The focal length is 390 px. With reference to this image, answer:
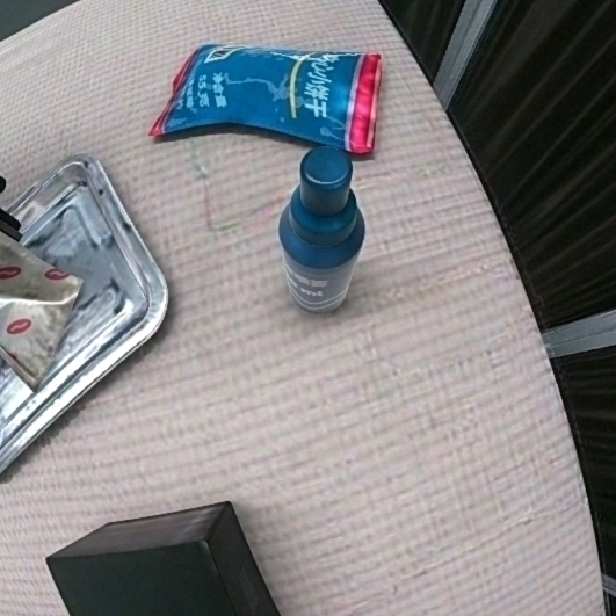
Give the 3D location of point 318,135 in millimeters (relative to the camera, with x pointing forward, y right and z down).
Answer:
(282, 5, -133)

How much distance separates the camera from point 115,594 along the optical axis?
0.491ft

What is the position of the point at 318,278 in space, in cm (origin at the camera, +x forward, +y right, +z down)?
(18.7, 0.5, -1.4)

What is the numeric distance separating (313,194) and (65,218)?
0.263 metres

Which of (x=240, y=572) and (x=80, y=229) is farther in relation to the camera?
(x=80, y=229)

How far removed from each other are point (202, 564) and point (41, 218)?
0.302 m

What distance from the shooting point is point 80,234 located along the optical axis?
282 millimetres

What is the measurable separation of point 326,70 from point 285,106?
5.3 cm

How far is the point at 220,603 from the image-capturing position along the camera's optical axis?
0.150m

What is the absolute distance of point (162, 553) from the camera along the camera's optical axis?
156 millimetres

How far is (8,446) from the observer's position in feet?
0.748

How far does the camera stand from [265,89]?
0.274m

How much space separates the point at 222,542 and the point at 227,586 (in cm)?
2.7

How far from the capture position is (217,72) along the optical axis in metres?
0.272

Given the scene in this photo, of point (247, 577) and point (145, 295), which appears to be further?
point (145, 295)

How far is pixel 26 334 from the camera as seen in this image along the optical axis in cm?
24.2

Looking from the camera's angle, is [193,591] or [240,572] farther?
[240,572]

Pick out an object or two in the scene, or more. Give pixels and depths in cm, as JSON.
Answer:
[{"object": "food package", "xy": [27, 326], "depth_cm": 24.2}, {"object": "blue snack package", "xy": [248, 81], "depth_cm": 27.1}, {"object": "blue bottle", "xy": [323, 267], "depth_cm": 17.1}, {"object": "dark box", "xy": [195, 603], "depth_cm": 15.0}]
